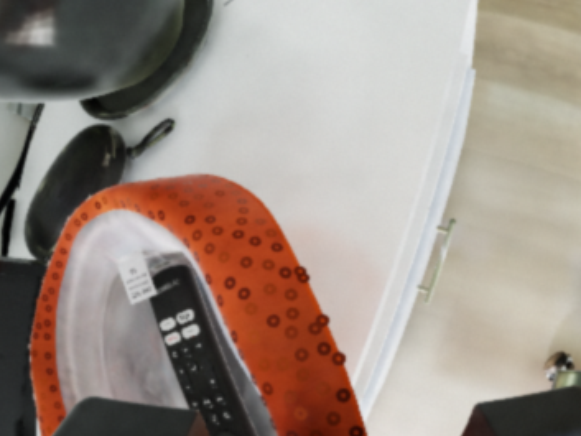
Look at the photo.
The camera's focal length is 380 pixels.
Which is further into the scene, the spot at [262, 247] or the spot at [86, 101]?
The spot at [86, 101].
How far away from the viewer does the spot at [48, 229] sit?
Approximately 293mm.
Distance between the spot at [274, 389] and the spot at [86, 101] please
Approximately 354mm.
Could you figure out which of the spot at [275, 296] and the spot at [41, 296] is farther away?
The spot at [41, 296].
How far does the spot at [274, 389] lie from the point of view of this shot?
Approximately 115mm.
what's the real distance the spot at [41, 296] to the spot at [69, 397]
Approximately 62mm.
